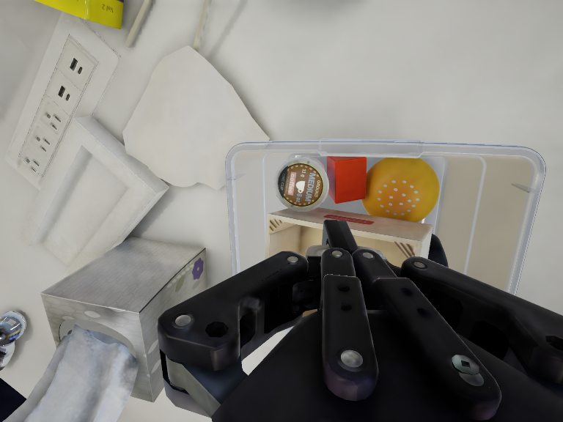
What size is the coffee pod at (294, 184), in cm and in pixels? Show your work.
Actual span ≈ 5.1 cm
Edge pixels: (273, 184), (329, 184)
Span in the image = 329 - 273 = 56 px
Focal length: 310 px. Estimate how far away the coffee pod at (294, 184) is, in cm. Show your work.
Depth = focal length * actual span / span in the image = 310 * 5.1 / 56 = 28.2 cm
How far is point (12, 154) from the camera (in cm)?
41.0
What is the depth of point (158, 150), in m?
0.336
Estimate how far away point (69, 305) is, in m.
0.291
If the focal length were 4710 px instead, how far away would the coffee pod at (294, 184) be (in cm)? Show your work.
Depth = focal length * actual span / span in the image = 4710 * 5.1 / 56 = 428.9 cm
